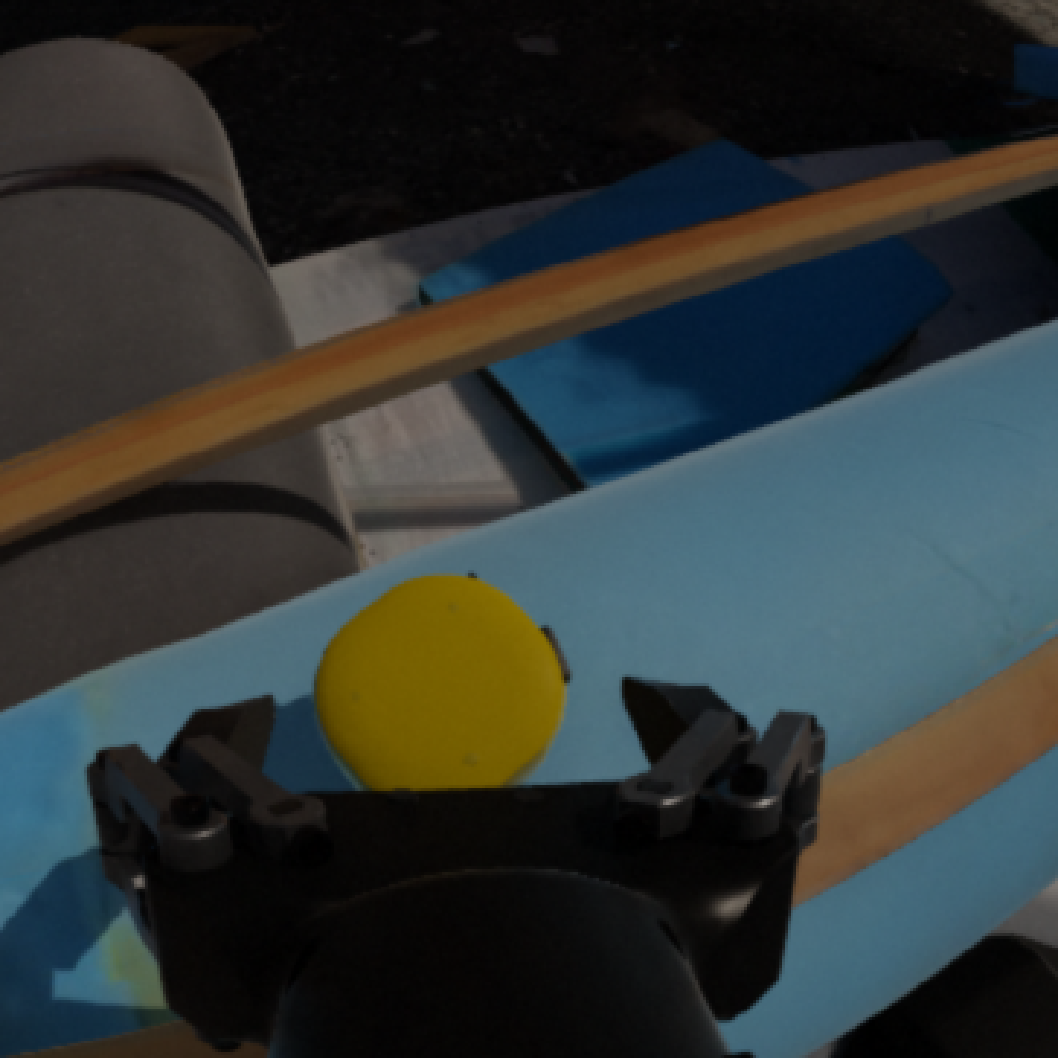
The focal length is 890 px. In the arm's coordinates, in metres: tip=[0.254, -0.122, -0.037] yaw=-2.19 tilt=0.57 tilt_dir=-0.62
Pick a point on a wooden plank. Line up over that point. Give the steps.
Wooden plank: at (835, 225)
Where the gripper would land: (447, 710)
Gap right in the image ≈ 0.265 m
Gap up in the image ≈ 0.313 m
Image right, in the arm's axes = (cos(yaw), sin(yaw)) = (cos(-2.19), sin(-2.19)) = (-0.580, -0.814)
Image up, in the arm's axes = (-sin(yaw), cos(yaw)) = (0.814, -0.580)
Move = gap right * image right + gap up * image up = 0.265 * (-0.580, -0.814) + 0.313 * (0.814, -0.580) = (0.101, -0.397) m
Goal = tip + move = (0.254, -0.122) + (0.101, -0.397) = (0.355, -0.519) m
Distance to move = sqrt(0.101^2 + (-0.397)^2) = 0.410 m
Lined up before moving (within 0.02 m)? 0.410 >= 0.02, so no
